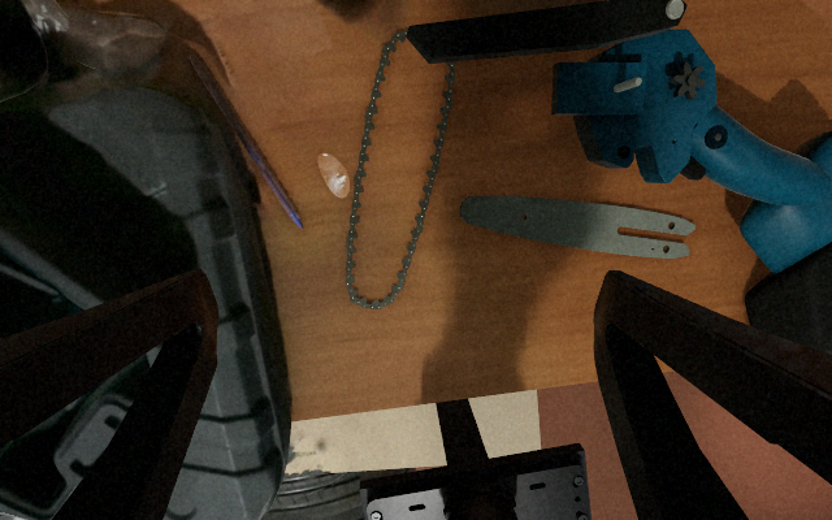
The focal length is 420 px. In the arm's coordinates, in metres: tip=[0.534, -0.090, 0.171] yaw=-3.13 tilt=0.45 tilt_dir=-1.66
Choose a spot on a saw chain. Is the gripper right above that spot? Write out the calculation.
Saw chain: pixel (411, 247)
Going straight down, the gripper lands at: (398, 220)
Gap right in the picture: about 0.011 m
Gap up in the picture: about -0.022 m
Picture right, in the arm's axes = (cos(yaw), sin(yaw)) = (cos(-3.13), sin(-3.13)) = (-1.000, -0.012)
Picture up, in the arm's axes = (-sin(yaw), cos(yaw)) = (0.012, -1.000)
Move = gap right * picture right + gap up * picture up = 0.011 * (-1.000, -0.012) + (-0.022) * (0.012, -1.000) = (-0.011, 0.022) m
Goal = tip + move = (0.534, -0.090) + (-0.011, 0.022) = (0.523, -0.068) m
Distance to move = sqrt((-0.011)^2 + 0.022^2) = 0.025 m
Lined up (within 0.02 m)? 0.025 >= 0.02, so no
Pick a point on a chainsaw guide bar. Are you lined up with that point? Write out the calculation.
Chainsaw guide bar: pixel (572, 217)
Going straight down, the gripper lands at: (398, 220)
Gap right in the picture: about 0.144 m
Gap up in the picture: about 0.001 m
Picture right, in the arm's axes = (cos(yaw), sin(yaw)) = (cos(-3.13), sin(-3.13)) = (-1.000, -0.012)
Picture up, in the arm's axes = (-sin(yaw), cos(yaw)) = (0.012, -1.000)
Move = gap right * picture right + gap up * picture up = 0.144 * (-1.000, -0.012) + 0.001 * (0.012, -1.000) = (-0.144, -0.003) m
Goal = tip + move = (0.534, -0.090) + (-0.144, -0.003) = (0.390, -0.093) m
Distance to move = sqrt((-0.144)^2 + (-0.003)^2) = 0.144 m
Lined up (within 0.02 m)? 0.144 >= 0.02, so no
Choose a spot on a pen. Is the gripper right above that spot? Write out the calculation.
Pen: pixel (200, 72)
Going straight down, the gripper lands at: (398, 220)
Gap right in the picture: about -0.146 m
Gap up in the picture: about 0.112 m
Picture right, in the arm's axes = (cos(yaw), sin(yaw)) = (cos(-3.13), sin(-3.13)) = (-1.000, -0.012)
Picture up, in the arm's axes = (-sin(yaw), cos(yaw)) = (0.012, -1.000)
Move = gap right * picture right + gap up * picture up = -0.146 * (-1.000, -0.012) + 0.112 * (0.012, -1.000) = (0.147, -0.110) m
Goal = tip + move = (0.534, -0.090) + (0.147, -0.110) = (0.681, -0.200) m
Distance to move = sqrt(0.147^2 + (-0.110)^2) = 0.184 m
Lined up (within 0.02 m)? 0.184 >= 0.02, so no
